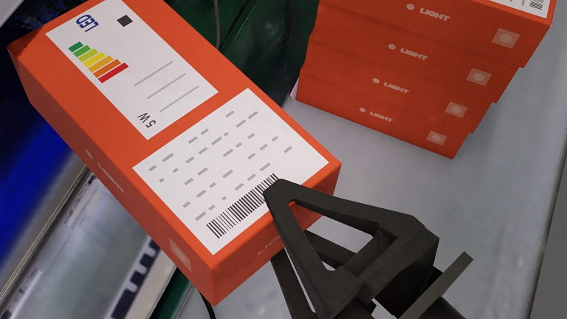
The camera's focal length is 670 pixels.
| the surface at column 292, row 172 depth estimate | 14in |
| closest to lens, the surface at column 370, row 309 or the surface at column 104, row 228 | the surface at column 370, row 309 |
| which farther the surface at column 65, row 1 vs the orange box seen at column 165, row 88 | the surface at column 65, row 1 |
| camera proximity the surface at column 27, row 166 vs the surface at column 293, row 280 | the surface at column 293, row 280 |
| distance from camera to the surface at column 101, row 268 | 22in |
| the surface at column 370, row 309 → the orange box seen at column 165, row 88 length | 7in |
